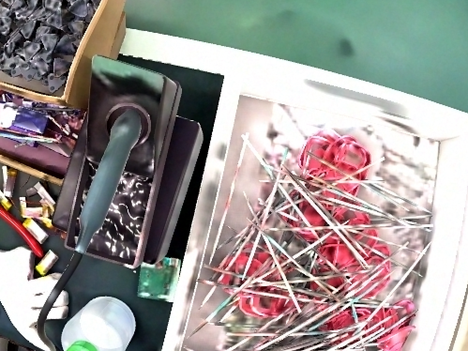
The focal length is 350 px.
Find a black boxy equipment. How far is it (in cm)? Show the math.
Location: (174, 189)
Edge pixels: (158, 261), (191, 120)
Span in pixels = sqrt((191 - 158)^2 + (261 - 120)^2) = 145 px
True span ≈ 13.3 cm
Depth = focal length * true span / span in pixels = 350 * 13.3 / 145 = 32.1 cm
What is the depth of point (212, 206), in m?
0.332
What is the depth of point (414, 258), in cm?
35.3
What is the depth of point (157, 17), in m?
0.442
